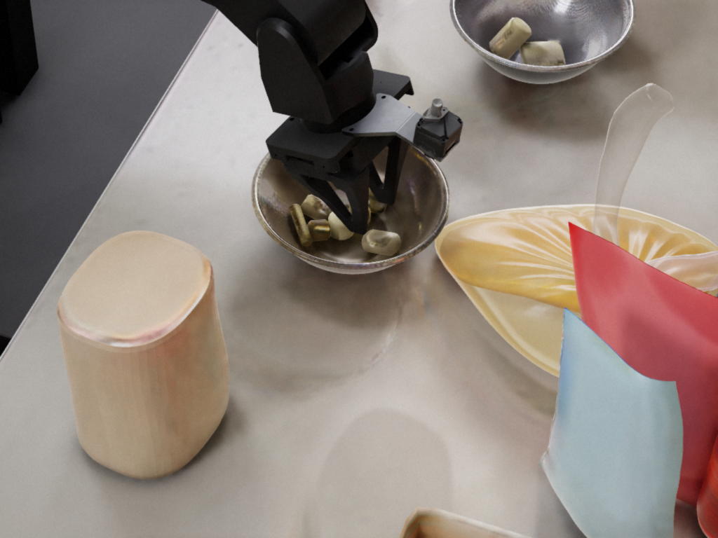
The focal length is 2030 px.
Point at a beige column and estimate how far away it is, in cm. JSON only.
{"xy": [116, 401], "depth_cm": 132.9}
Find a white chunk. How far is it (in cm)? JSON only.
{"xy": [388, 239], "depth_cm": 152.8}
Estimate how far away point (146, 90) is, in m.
2.362
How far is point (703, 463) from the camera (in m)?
1.359
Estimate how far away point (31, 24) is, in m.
2.323
